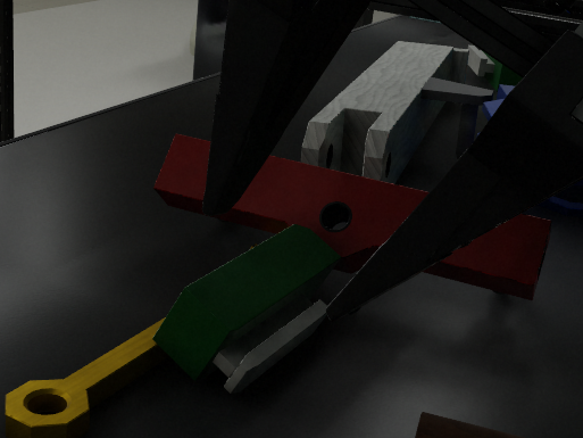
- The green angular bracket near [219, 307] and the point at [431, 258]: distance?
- about 5.9cm
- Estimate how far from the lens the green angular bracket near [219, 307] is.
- about 24.8cm
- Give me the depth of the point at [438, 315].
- about 31.0cm
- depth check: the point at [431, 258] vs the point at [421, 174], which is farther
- the point at [421, 174]
